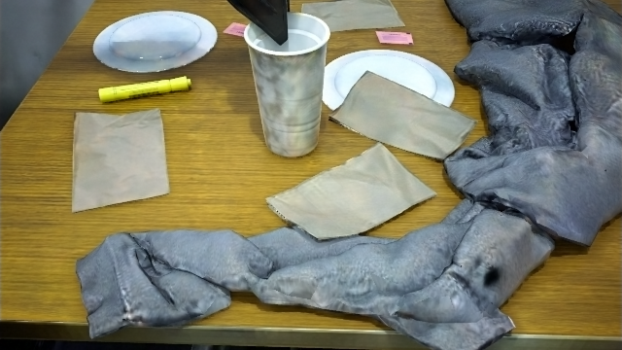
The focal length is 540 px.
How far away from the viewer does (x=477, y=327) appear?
45.8cm

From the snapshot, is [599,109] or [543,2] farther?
[543,2]

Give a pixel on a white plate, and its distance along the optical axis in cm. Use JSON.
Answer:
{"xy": [117, 50], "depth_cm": 80.6}

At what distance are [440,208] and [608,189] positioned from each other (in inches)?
6.56

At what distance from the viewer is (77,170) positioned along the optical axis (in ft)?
2.051

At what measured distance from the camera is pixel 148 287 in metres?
0.470

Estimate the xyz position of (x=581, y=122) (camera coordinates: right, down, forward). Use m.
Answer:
(0.298, -0.057, 0.596)

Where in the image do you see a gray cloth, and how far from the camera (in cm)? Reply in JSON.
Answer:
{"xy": [170, 275], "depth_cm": 49.1}

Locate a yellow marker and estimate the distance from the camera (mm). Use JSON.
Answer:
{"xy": [110, 95], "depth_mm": 715}

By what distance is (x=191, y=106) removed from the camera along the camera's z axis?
719 mm

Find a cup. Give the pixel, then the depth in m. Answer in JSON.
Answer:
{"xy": [291, 126], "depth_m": 0.604}

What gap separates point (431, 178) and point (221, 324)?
28.7cm

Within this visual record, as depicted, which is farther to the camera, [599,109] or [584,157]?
[599,109]

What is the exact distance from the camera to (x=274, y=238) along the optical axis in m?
0.522

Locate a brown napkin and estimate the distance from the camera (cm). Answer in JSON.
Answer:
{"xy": [340, 195], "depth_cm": 59.4}

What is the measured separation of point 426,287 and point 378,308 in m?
0.045

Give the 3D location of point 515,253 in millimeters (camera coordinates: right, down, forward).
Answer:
(185, 71, 489)

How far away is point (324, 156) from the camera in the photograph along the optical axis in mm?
646

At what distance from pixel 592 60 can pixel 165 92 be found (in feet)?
1.808

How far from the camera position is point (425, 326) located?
1.508 feet

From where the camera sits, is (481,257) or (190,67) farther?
(190,67)

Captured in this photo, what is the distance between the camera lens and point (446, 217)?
557 millimetres
